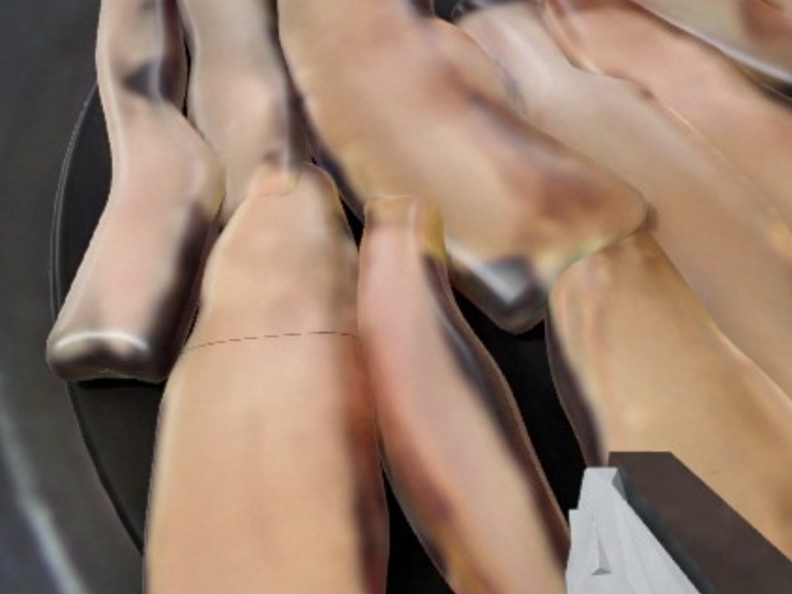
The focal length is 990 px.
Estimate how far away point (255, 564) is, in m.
0.14
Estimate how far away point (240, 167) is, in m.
0.19
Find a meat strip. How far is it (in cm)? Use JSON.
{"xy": [279, 289], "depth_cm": 17.2}
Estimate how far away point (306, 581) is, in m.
0.14
